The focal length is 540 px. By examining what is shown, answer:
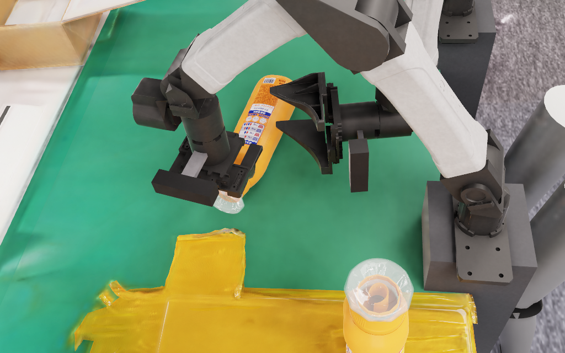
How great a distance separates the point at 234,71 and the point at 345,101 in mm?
483

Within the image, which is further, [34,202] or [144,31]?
[144,31]

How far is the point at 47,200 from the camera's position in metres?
1.010

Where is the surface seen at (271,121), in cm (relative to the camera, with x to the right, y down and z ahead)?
(-2.0, -10.2, 98.4)

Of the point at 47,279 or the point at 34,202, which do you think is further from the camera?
the point at 34,202

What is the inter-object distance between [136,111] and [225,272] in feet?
0.978

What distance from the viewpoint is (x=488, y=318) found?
2.850ft

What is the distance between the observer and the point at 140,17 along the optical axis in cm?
133.9

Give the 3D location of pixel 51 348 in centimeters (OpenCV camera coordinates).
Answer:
(-35.7, 26.5, 82.8)

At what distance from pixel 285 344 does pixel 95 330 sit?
30.1cm

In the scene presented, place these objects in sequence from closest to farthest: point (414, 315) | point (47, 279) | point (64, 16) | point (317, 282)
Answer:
1. point (414, 315)
2. point (317, 282)
3. point (47, 279)
4. point (64, 16)

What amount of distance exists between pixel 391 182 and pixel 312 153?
18.6 cm

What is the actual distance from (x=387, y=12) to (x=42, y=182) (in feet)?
2.561

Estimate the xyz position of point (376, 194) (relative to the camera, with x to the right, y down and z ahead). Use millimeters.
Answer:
(163, 31, 937)

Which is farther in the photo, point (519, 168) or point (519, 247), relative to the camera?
point (519, 168)

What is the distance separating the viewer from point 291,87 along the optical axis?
0.806 metres

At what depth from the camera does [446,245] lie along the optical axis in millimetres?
758

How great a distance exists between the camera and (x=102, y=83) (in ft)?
3.942

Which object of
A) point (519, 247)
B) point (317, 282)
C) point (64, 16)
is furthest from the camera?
point (64, 16)

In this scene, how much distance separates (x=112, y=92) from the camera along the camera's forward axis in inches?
46.34

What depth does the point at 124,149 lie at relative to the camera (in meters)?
1.069

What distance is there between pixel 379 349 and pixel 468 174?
9.69 inches

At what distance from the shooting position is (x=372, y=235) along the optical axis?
0.888m
